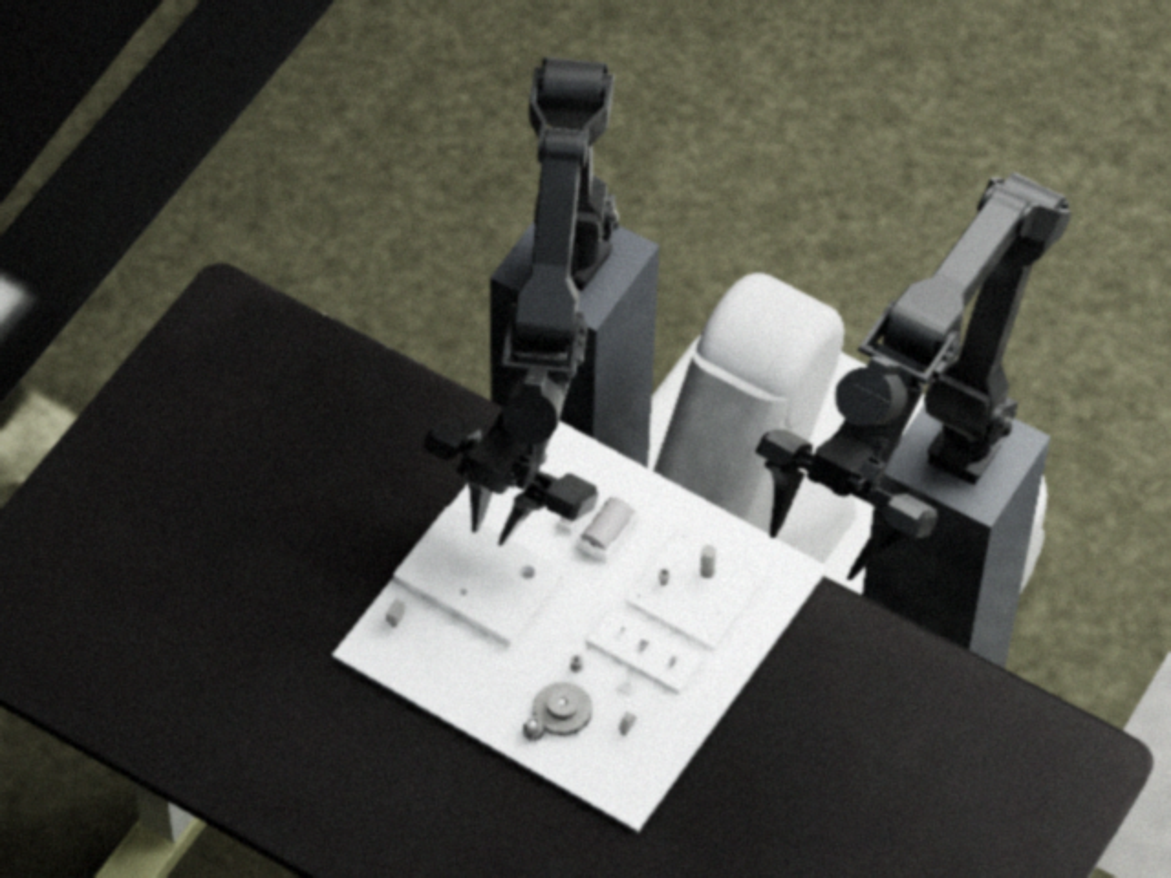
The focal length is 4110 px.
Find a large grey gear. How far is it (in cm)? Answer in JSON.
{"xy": [553, 725], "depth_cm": 430.1}
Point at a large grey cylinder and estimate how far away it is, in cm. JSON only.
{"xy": [606, 520], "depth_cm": 441.6}
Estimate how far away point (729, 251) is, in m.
5.64
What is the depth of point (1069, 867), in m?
4.24
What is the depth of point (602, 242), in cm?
464.8
